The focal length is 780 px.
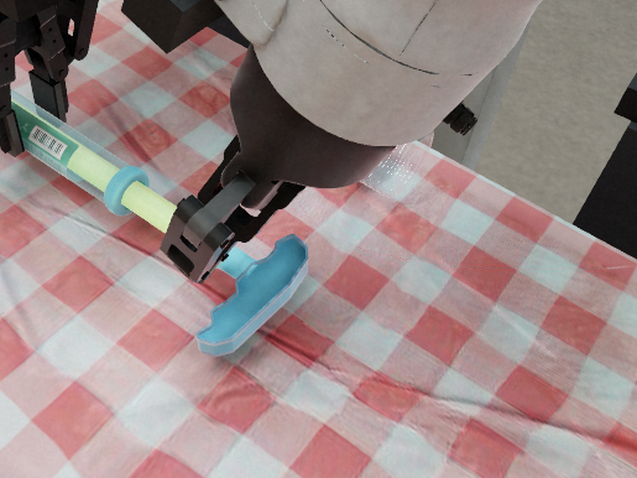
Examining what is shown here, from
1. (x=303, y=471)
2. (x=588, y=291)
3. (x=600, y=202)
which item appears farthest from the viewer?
(x=600, y=202)

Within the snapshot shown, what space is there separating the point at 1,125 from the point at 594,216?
19.90 inches

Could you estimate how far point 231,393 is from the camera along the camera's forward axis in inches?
17.25

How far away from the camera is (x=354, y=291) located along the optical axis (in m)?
0.494

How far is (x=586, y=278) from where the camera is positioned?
525mm

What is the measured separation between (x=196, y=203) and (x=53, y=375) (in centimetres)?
16.9

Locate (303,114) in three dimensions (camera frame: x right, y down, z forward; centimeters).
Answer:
(-0.5, -4.5, 28.0)

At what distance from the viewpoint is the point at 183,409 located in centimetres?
42.8

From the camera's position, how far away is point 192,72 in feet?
2.006

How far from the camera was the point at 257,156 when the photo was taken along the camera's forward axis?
1.053 ft

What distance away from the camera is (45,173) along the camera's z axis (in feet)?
1.722

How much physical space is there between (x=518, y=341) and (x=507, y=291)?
38 millimetres

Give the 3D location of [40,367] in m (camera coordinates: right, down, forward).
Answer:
(-0.156, 0.072, 0.433)

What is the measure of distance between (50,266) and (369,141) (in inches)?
10.69

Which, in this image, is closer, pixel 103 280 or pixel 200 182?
pixel 103 280

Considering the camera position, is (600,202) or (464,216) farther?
(600,202)

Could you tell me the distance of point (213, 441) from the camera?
1.374 feet
